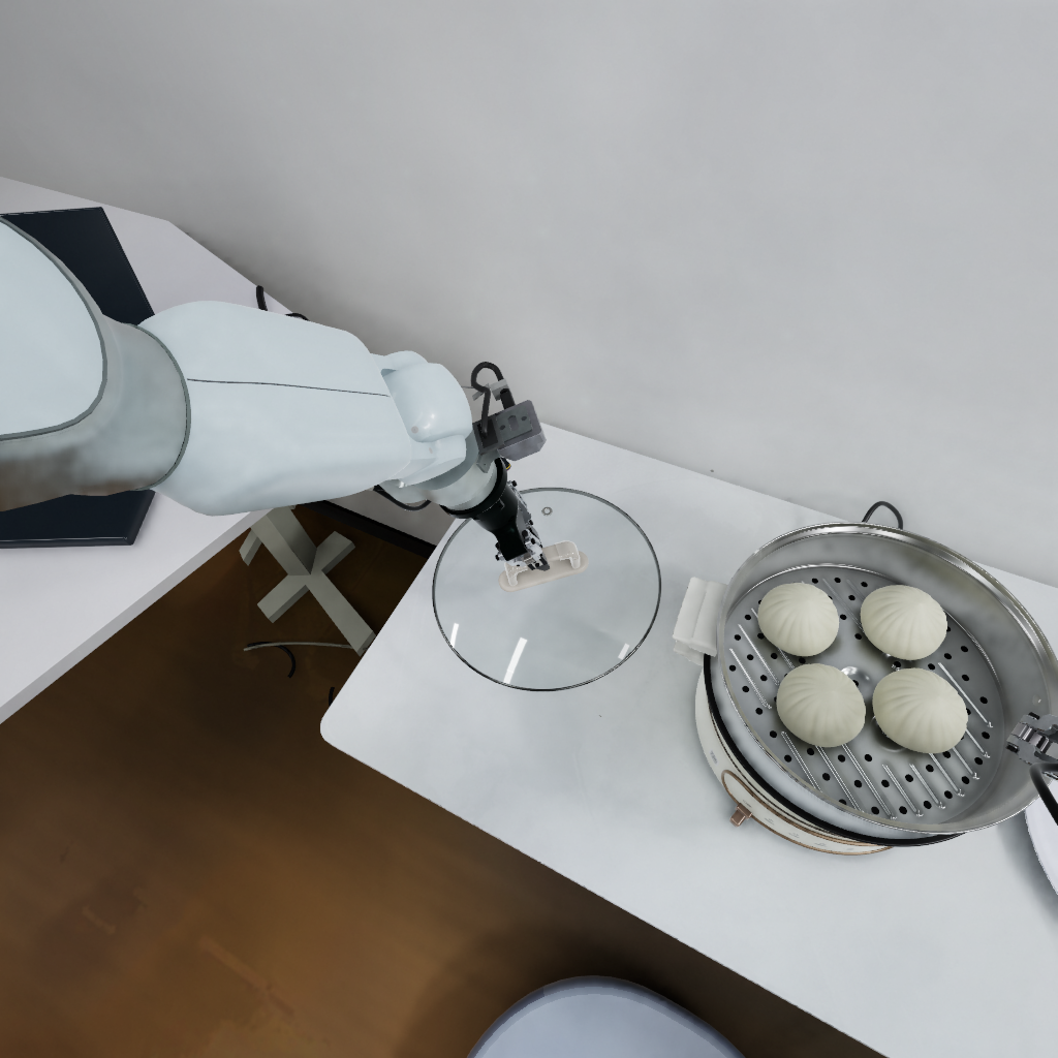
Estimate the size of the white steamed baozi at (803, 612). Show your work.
Real size: about 7.3 cm
Edge pixels: (773, 643), (824, 593)
Size in pixels = sqrt((824 - 773)^2 + (643 - 593)^2) = 71 px
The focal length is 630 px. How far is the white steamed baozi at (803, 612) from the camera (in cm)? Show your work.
Distance = focal length * real size / size in pixels = 630 * 7.3 / 71 = 64.8 cm
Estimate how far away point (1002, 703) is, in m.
0.615
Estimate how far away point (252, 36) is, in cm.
75.3
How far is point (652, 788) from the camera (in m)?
0.728
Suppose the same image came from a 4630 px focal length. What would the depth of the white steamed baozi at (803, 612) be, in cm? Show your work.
Distance = focal length * real size / size in pixels = 4630 * 7.3 / 71 = 476.0 cm
